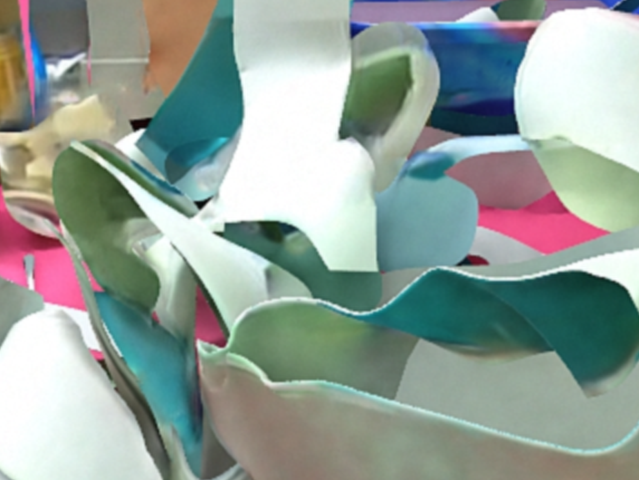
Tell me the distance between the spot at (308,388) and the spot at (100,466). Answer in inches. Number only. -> 4.5
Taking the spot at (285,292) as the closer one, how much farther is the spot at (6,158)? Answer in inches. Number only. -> 8.4
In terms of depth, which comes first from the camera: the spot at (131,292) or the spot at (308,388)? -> spot at (308,388)
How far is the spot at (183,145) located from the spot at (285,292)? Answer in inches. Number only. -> 6.7
